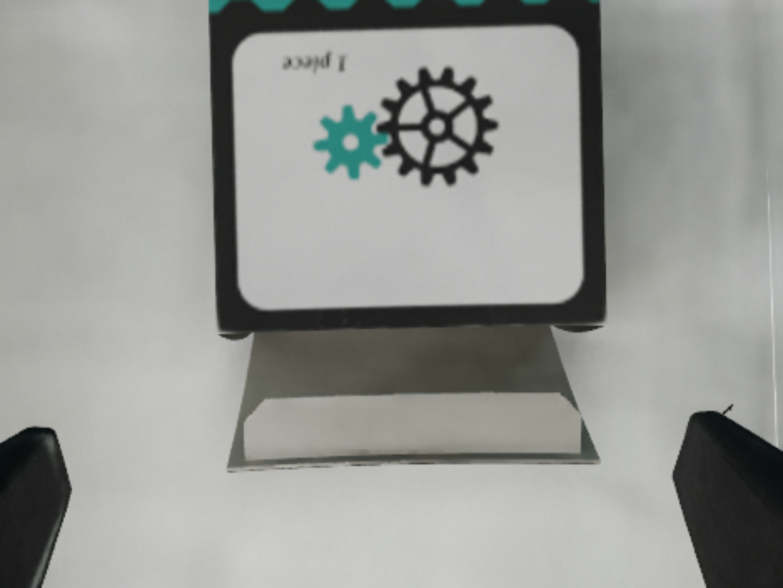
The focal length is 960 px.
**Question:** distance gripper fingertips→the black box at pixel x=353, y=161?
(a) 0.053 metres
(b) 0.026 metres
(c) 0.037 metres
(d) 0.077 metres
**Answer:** a

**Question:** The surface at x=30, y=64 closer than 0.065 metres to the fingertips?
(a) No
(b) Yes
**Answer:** a

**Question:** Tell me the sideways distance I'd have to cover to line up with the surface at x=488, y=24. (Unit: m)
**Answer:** right 0.017 metres

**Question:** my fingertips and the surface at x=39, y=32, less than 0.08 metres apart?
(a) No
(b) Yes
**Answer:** a

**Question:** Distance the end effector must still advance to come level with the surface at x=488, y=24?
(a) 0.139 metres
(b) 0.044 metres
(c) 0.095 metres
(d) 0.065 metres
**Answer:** d

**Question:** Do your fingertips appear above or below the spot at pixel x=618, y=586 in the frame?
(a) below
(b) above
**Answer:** b

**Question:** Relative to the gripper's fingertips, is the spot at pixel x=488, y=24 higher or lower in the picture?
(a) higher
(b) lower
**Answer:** a

